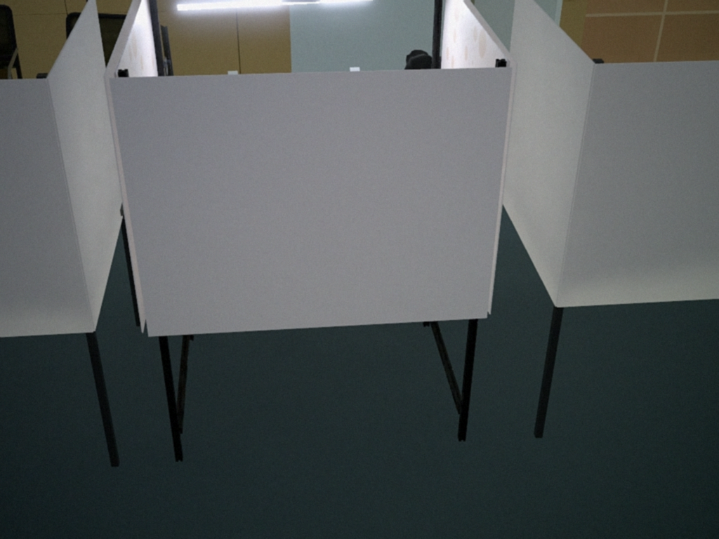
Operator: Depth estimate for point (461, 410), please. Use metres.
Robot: 3.73 m
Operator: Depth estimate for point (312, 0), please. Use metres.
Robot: 3.65 m
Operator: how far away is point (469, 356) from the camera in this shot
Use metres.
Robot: 3.57 m
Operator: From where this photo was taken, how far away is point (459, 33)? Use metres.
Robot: 3.57 m
